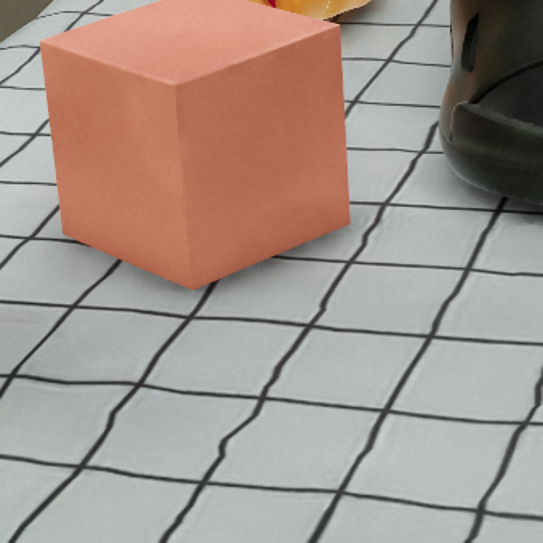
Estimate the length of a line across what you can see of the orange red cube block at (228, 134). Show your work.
Real size ≈ 9.6 cm
Edge pixels: (53, 156), (345, 120)
Size in pixels = √((345 - 53)² + (156 - 120)²) = 294 px
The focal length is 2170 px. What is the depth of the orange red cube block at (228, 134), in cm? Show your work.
Distance = focal length · real size / size in pixels = 2170 · 9.6 / 294 = 70.9 cm
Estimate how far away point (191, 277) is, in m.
0.68
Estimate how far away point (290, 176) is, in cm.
69.2
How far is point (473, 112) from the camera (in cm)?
71.6
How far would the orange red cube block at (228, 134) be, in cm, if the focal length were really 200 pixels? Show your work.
Distance = focal length · real size / size in pixels = 200 · 9.6 / 294 = 6.5 cm
